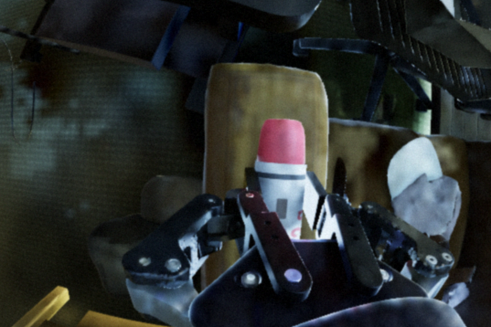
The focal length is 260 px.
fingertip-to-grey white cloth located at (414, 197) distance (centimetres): 39
